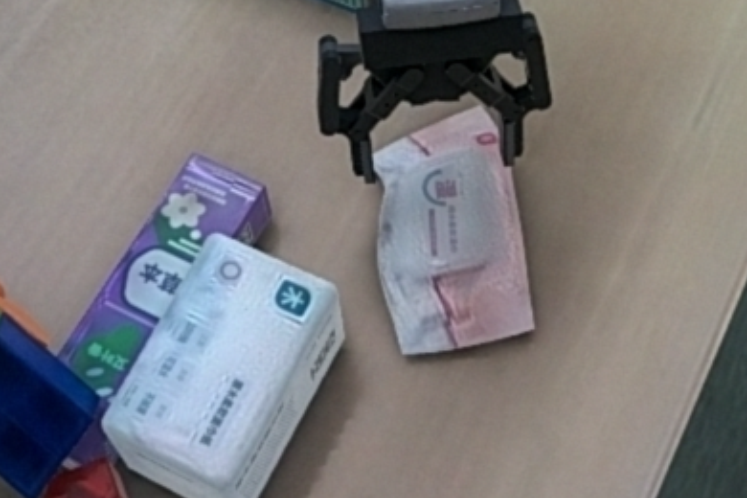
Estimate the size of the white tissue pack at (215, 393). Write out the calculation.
Physical size ≈ 15.5 cm
Opposite edges: (165, 486), (285, 264)
Size in the image = √((285 − 165)² + (486 − 264)²) = 252 px
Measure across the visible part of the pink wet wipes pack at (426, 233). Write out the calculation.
Physical size ≈ 9.8 cm
Opposite edges: (377, 242), (518, 218)
Size in the image = √((518 − 377)² + (242 − 218)²) = 143 px
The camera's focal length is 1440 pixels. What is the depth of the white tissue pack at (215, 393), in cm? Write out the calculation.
Depth = focal length × physical size ÷ size in the image = 1440 × 15.5 ÷ 252 = 88.6 cm
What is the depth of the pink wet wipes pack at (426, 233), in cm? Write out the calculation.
Depth = focal length × physical size ÷ size in the image = 1440 × 9.8 ÷ 143 = 98.7 cm
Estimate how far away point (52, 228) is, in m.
0.995
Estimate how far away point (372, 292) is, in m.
0.975
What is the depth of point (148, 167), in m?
1.016
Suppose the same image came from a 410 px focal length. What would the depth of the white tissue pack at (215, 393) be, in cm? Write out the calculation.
Depth = focal length × physical size ÷ size in the image = 410 × 15.5 ÷ 252 = 25.2 cm
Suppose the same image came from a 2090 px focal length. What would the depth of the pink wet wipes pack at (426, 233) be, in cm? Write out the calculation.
Depth = focal length × physical size ÷ size in the image = 2090 × 9.8 ÷ 143 = 143.2 cm
